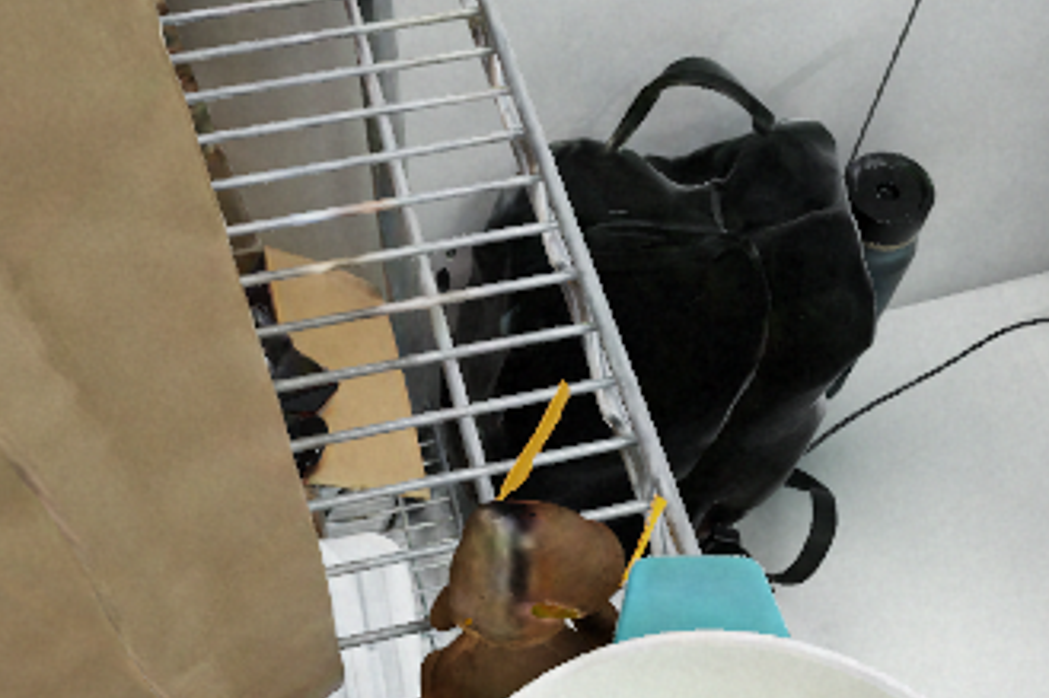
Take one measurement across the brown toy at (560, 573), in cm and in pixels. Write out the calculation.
Physical size ≈ 3.8 cm
Edge pixels: (462, 534), (615, 595)
Size in pixels = sqrt((615 - 462)^2 + (595 - 534)^2) = 165 px
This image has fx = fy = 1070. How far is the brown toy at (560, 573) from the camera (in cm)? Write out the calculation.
Depth = focal length * physical size / size in pixels = 1070 * 3.8 / 165 = 24.6 cm
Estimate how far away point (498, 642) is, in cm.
24.0
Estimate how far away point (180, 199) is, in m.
0.13
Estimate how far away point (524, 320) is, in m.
0.81
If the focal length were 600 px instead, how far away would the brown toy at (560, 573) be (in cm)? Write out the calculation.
Depth = focal length * physical size / size in pixels = 600 * 3.8 / 165 = 13.8 cm
